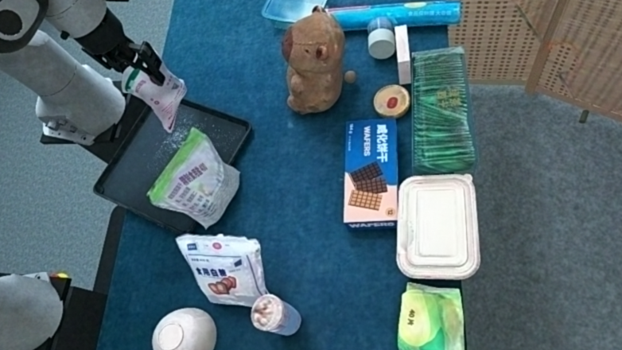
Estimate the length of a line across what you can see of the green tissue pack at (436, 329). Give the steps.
True size ≈ 10.3 cm
Endpoints: (398, 329), (463, 329)
Size in the image = 463 - 398 = 65 px
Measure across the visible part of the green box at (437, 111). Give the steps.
True size ≈ 10.6 cm
Endpoints: (412, 111), (472, 111)
Size in the image = 472 - 412 = 60 px
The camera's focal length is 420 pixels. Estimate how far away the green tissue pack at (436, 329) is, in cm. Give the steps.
Distance from the camera = focal length × true size / size in the image = 420 × 10.3 / 65 = 66.6 cm
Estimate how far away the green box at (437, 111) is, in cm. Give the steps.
Distance from the camera = focal length × true size / size in the image = 420 × 10.6 / 60 = 74.2 cm
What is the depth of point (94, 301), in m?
0.953
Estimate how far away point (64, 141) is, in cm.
102.7
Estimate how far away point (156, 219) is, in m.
0.901
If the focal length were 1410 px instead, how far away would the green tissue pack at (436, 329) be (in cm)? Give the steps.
Distance from the camera = focal length × true size / size in the image = 1410 × 10.3 / 65 = 223.4 cm
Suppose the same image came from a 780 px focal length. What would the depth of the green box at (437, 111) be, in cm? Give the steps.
Distance from the camera = focal length × true size / size in the image = 780 × 10.6 / 60 = 137.8 cm
